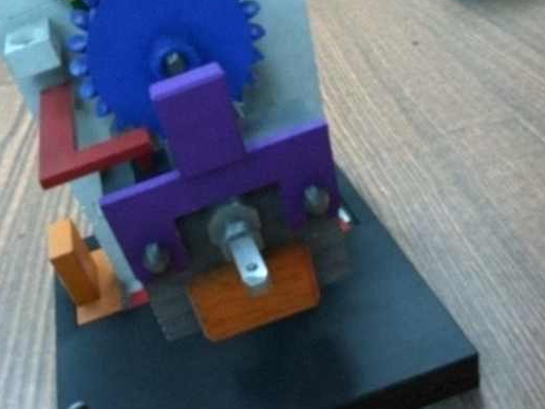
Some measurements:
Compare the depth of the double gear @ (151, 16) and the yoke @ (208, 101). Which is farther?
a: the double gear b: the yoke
a
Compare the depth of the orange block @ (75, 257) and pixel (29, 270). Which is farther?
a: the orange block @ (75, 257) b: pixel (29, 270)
b
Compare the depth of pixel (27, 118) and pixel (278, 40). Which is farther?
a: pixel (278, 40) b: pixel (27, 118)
b
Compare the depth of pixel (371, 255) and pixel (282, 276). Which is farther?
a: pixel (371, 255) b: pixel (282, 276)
a
